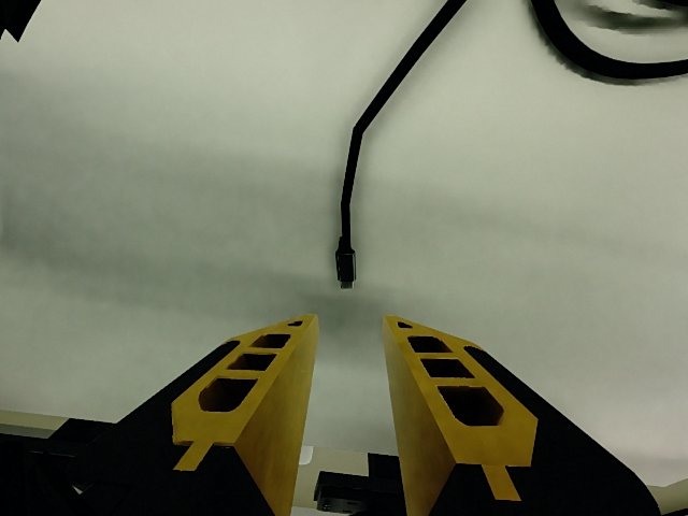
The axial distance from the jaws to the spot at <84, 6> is 0.031 meters.
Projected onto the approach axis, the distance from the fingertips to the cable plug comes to 0.026 meters.
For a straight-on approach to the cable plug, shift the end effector 0.001 meters left and 0.017 meters up.
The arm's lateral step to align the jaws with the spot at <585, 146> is 0.101 meters right.
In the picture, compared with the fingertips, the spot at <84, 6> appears higher.
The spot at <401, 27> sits 0.118 meters from the gripper's fingertips.
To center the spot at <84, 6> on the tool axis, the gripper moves 0.098 meters left and 0.119 meters up.
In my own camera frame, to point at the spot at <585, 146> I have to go up.
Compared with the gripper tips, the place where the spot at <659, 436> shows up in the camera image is lower.
